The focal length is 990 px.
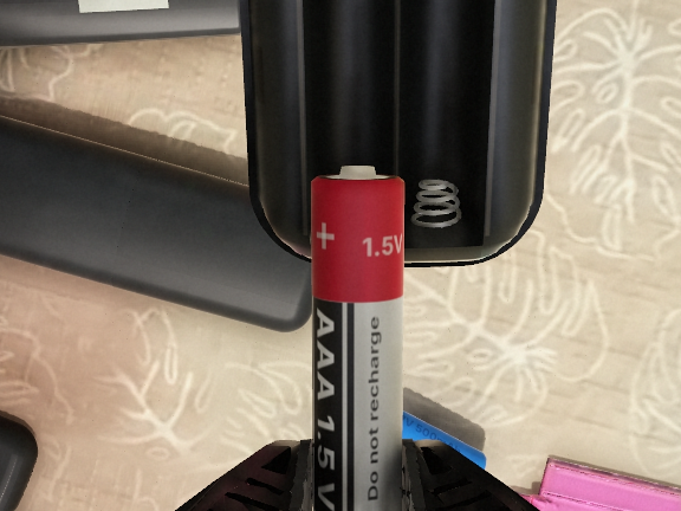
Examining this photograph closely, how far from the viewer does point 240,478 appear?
4.17 inches

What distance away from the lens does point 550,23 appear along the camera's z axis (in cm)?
12.1

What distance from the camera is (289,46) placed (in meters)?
0.117

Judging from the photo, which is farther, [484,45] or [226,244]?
[226,244]

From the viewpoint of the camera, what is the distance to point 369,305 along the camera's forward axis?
0.107 meters

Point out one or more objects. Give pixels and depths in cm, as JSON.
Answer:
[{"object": "dark grey remote", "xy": [8, 213], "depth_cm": 33.9}]

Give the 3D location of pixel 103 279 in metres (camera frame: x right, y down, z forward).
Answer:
(-0.082, 0.008, 0.346)

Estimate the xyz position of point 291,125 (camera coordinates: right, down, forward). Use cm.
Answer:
(-0.6, -1.6, 12.1)

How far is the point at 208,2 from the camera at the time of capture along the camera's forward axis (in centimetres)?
33.9

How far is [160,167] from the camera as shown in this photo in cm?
34.3

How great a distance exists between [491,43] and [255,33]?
0.028 metres

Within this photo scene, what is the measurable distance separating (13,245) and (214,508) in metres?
0.262

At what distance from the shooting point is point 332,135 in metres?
0.132

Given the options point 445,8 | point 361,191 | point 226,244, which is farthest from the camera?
point 226,244

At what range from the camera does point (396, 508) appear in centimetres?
11.3

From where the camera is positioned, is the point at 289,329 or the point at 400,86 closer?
the point at 400,86

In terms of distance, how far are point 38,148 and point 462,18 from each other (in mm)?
245

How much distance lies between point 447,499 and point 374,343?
0.059ft
